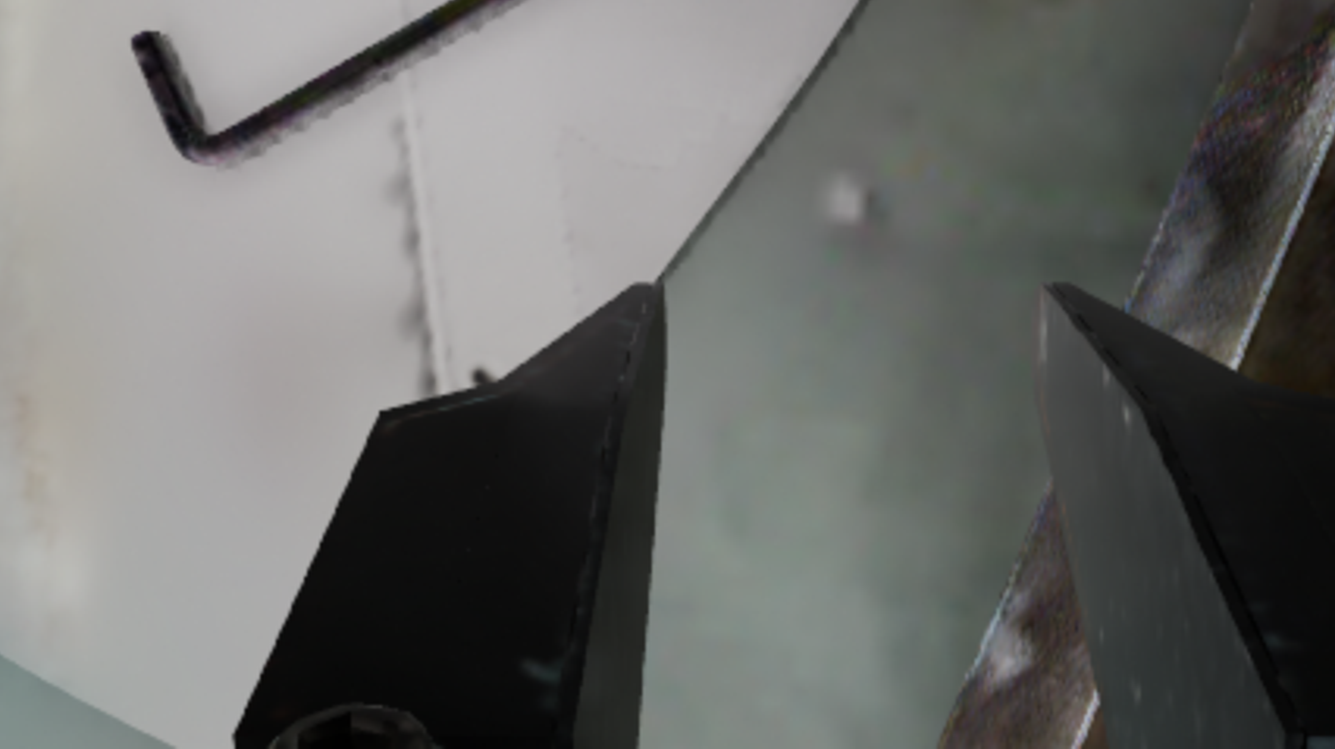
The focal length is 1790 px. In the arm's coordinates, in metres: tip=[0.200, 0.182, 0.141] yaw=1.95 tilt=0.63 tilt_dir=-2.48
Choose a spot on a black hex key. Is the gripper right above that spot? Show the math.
Black hex key: at (173, 120)
Spot straight below the gripper: (1000, 507)
Gap right in the picture ≈ -0.132 m
Gap up in the picture ≈ 0.065 m
Picture right, in the arm's axes = (cos(yaw), sin(yaw)) = (cos(1.95), sin(1.95)) = (-0.370, 0.929)
Picture up, in the arm's axes = (-sin(yaw), cos(yaw)) = (-0.929, -0.370)
Move = gap right × picture right + gap up × picture up = -0.132 × (-0.370, 0.929) + 0.065 × (-0.929, -0.370) = (-0.012, -0.147) m
Target = tip + move = (0.200, 0.182) + (-0.012, -0.147) = (0.188, 0.035) m
Length of the move = √((-0.012)² + (-0.147)²) = 0.147 m
Lined up (within 0.02 m)? 0.147 ≥ 0.02, so no
